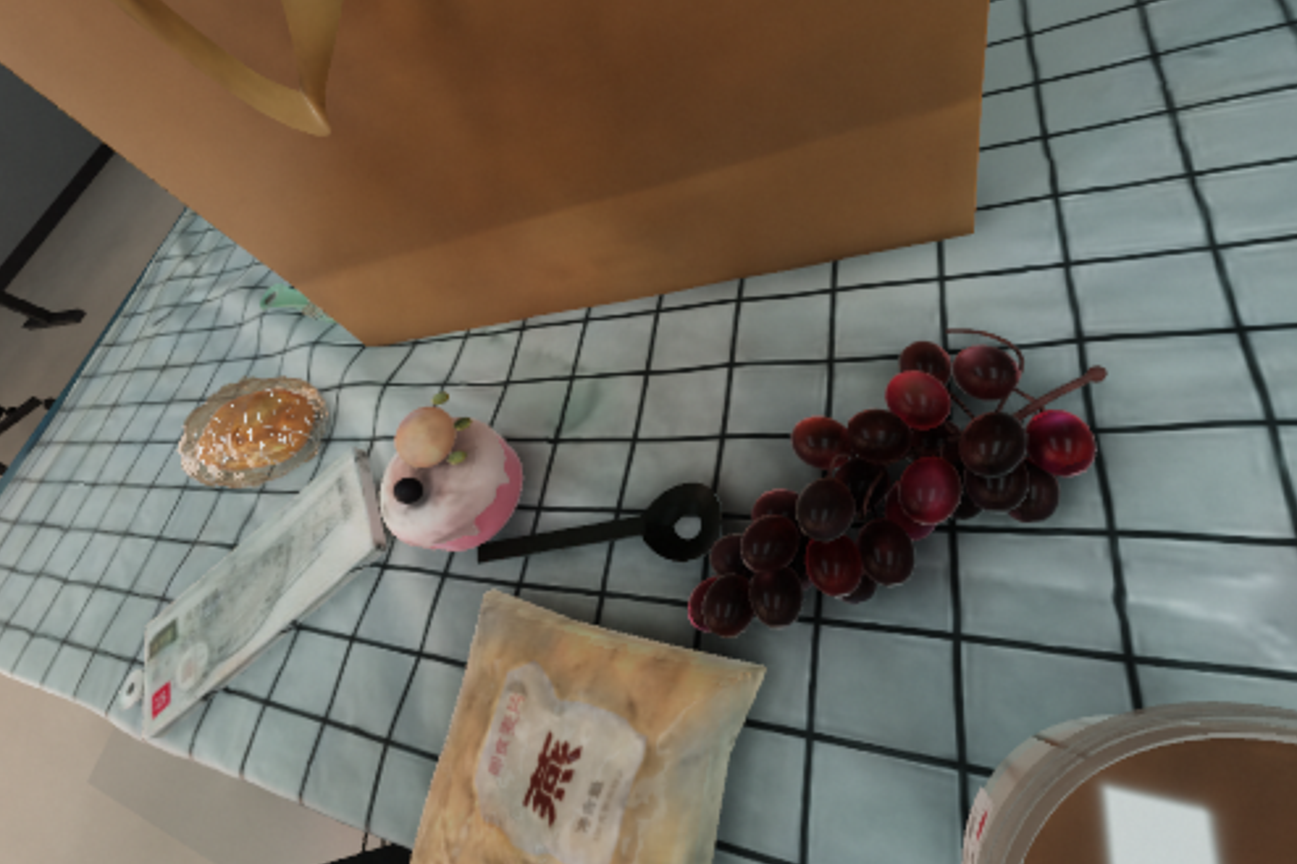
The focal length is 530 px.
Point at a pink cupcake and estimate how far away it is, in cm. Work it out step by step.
Location: (442, 505)
Endpoints: (434, 548), (471, 418)
Span in pixels = sqrt((471 - 434)^2 + (548 - 418)^2) = 135 px
Actual span: about 6.5 cm
Depth = focal length * actual span / span in pixels = 530 * 6.5 / 135 = 25.5 cm
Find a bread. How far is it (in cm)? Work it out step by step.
Location: (282, 429)
Endpoints: (253, 375), (253, 488)
Span in pixels = 488 - 375 = 113 px
Actual span: about 7.4 cm
Depth = focal length * actual span / span in pixels = 530 * 7.4 / 113 = 34.7 cm
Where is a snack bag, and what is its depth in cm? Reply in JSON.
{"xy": [557, 728], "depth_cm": 19.2}
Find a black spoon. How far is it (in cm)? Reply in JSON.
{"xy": [678, 502], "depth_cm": 23.9}
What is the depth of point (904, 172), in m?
0.223
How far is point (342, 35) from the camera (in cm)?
19.7
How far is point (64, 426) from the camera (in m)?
0.535
